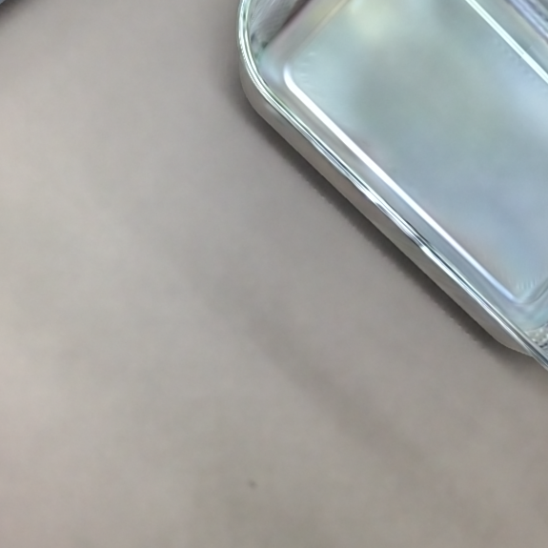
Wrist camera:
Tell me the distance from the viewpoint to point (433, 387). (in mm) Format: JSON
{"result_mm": 336}
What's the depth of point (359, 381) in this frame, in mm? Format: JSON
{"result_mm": 330}
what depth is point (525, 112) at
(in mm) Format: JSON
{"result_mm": 343}
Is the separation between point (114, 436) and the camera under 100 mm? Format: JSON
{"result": false}
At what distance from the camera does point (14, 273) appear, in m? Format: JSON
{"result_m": 0.305}
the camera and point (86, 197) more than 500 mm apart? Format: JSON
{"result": false}
